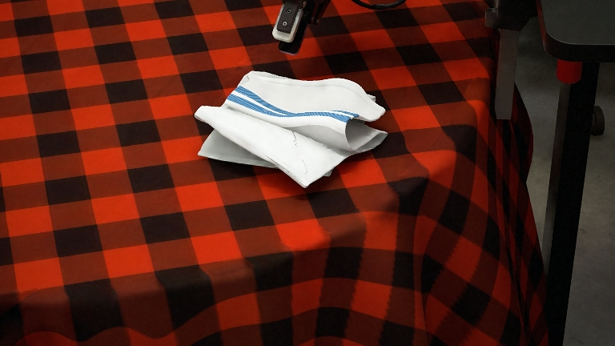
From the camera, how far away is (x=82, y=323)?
1.300 meters

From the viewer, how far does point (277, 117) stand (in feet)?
4.758

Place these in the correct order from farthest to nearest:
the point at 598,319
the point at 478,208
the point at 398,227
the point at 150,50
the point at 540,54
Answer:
the point at 540,54 > the point at 598,319 > the point at 150,50 > the point at 478,208 > the point at 398,227

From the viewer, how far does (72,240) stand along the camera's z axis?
1362 millimetres

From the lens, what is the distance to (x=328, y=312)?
1411mm

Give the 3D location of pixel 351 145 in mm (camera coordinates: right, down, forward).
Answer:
(43, -27, 1443)

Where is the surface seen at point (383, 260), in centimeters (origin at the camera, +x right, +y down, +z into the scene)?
(7.3, 8.4, 140.7)

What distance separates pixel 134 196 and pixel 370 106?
0.256 metres

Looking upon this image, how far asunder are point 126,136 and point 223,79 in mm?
141

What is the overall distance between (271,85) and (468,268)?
278 millimetres

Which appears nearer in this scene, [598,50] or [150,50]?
[598,50]

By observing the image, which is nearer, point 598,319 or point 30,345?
point 30,345

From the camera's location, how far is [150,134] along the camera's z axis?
150.0cm

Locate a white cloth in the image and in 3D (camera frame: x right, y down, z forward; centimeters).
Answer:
(258, 136), at (-4.8, -3.5, 142.6)

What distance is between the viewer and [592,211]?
2.609m

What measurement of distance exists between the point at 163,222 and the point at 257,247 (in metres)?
0.097

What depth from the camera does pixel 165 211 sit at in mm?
1397

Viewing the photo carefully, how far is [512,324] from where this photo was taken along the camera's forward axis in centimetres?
158.5
